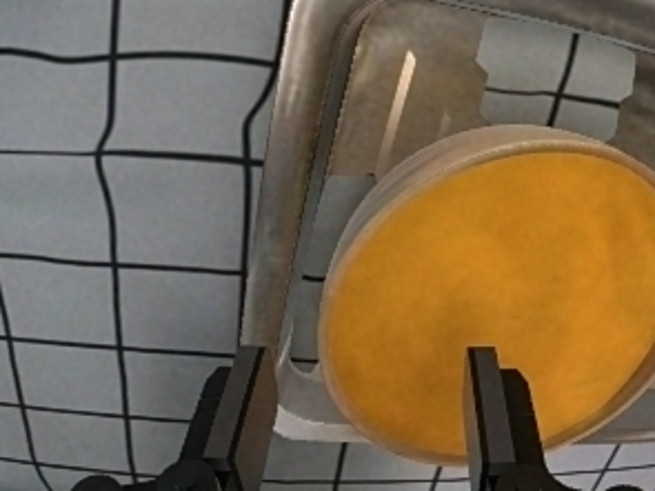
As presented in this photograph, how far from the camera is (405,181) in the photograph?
0.499 feet

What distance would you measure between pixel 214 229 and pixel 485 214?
0.095 m

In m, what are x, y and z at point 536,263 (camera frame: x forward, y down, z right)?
(0.169, 0.005, 0.058)

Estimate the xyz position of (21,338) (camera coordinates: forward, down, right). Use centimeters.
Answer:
(23.2, 3.7, -12.4)

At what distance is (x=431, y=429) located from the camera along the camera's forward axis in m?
0.193

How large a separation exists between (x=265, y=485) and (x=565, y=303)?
0.175 meters

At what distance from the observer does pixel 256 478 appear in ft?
0.445

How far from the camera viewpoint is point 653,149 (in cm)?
20.4

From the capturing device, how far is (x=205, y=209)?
8.20 inches

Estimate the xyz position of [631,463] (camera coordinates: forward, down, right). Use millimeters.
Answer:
(299, 119, 162)

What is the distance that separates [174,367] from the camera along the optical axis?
0.243 metres

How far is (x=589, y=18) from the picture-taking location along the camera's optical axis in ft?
0.540

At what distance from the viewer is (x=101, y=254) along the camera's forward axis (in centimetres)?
21.5

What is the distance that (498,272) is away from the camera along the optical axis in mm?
170
